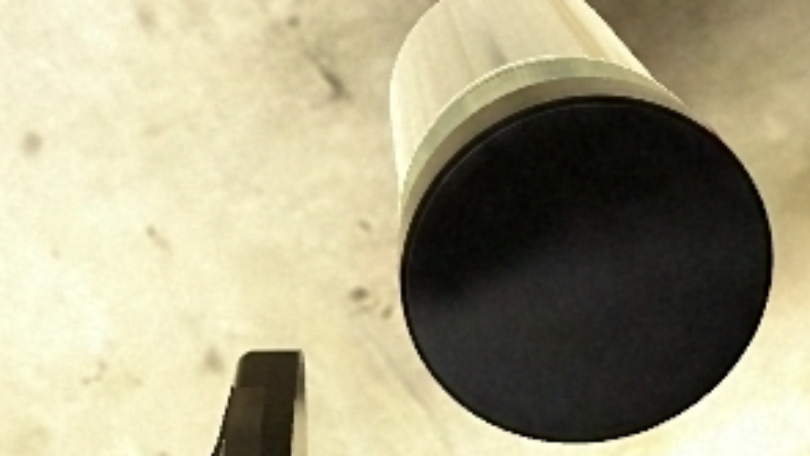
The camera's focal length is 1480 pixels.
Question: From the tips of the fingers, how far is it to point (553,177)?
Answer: 1.4 inches.

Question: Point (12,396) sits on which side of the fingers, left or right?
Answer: Left.

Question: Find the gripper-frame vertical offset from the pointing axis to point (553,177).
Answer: Up 0.6 inches.

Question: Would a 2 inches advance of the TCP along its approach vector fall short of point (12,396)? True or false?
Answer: True.

